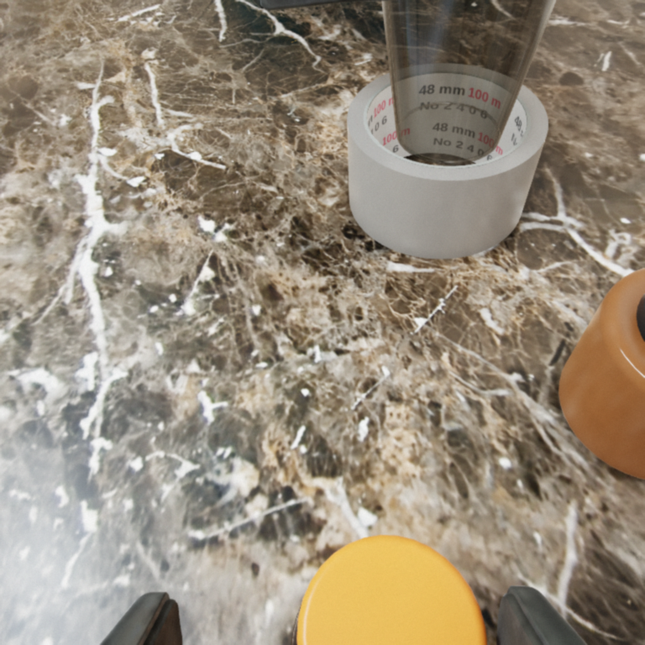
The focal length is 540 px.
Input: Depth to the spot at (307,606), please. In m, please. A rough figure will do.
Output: About 0.10 m from the camera.
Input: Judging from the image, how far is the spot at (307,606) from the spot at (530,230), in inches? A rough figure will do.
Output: The distance is about 9 in.
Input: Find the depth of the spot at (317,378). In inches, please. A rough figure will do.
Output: Its depth is about 9 in.
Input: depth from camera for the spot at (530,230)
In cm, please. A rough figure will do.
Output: I'd estimate 28 cm.
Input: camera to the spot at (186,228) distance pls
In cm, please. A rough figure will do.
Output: About 30 cm from the camera.
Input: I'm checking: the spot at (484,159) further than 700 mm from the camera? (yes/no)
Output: no
